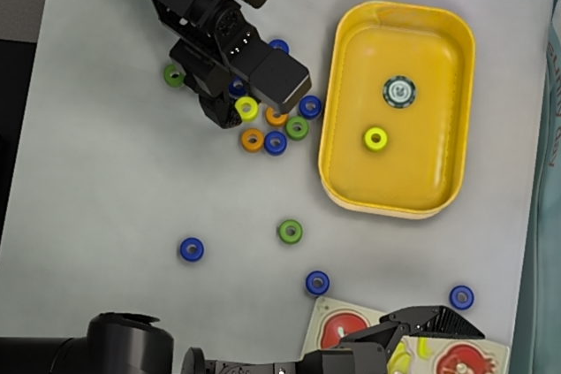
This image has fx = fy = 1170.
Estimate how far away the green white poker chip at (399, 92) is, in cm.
141.1
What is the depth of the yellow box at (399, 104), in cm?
142.9
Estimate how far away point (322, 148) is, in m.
1.330
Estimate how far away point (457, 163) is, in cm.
134.9
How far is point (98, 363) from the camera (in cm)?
97.1
